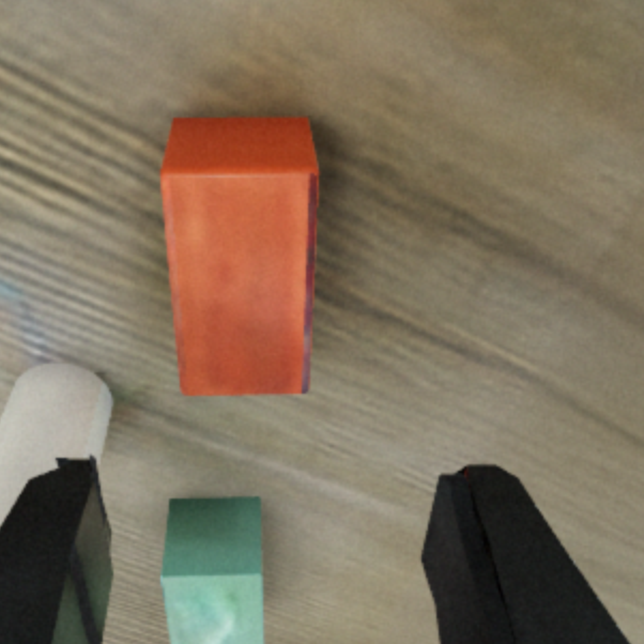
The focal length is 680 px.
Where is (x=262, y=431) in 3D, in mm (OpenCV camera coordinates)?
(-19, 33, 215)

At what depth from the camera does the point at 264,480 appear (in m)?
0.229

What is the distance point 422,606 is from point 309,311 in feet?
0.583

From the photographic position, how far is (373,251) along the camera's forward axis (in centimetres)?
17.6

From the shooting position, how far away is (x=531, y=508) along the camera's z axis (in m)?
0.101

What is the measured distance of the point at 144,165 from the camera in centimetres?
15.5

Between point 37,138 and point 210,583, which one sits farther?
point 210,583

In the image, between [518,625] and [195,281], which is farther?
[195,281]

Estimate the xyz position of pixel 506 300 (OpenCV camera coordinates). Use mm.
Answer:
(49, -7, 190)

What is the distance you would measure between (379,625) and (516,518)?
0.211 metres

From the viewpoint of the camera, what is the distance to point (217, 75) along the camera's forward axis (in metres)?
0.143

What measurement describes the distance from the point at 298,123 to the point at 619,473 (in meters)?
0.166

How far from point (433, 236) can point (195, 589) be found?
0.418 ft

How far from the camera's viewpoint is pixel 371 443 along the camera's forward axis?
222 millimetres

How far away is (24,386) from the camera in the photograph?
0.604ft

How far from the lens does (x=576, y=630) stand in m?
0.087

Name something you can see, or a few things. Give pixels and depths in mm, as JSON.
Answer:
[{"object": "orange-red block", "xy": [238, 302], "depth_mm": 146}, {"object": "green block", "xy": [221, 602], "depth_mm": 219}]

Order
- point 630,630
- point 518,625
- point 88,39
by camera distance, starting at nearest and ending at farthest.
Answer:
point 518,625 → point 88,39 → point 630,630
